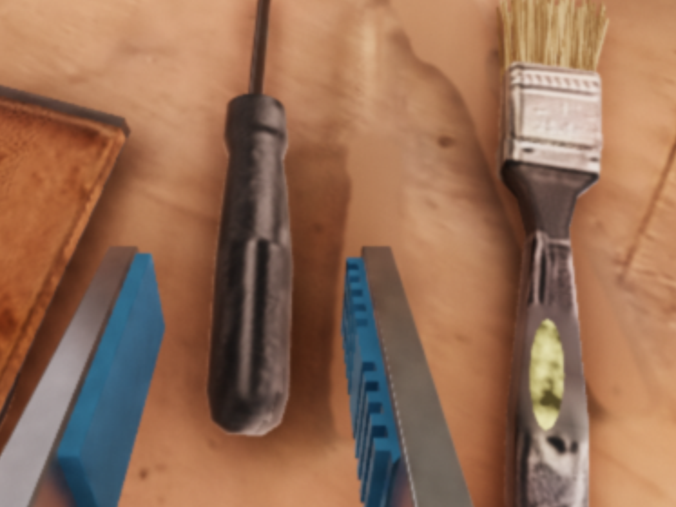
- Estimate depth: the paint brush at [566, 154]. Use inches.
- The camera is separated from the paint brush at [566, 154] by 6.0 inches.
- Estimate depth: the point at [361, 315]. Use inches.
- The camera is separated from the point at [361, 315] by 3.7 inches.
- Estimate depth: the black screwdriver at [265, 377]. Use inches.
- The camera is separated from the black screwdriver at [265, 377] by 4.5 inches.
- Estimate depth: the point at [86, 334]. Use inches.
- The camera is separated from the point at [86, 334] by 3.3 inches.
- Estimate depth: the point at [573, 335]. Use inches.
- The camera is separated from the point at [573, 335] by 5.3 inches.
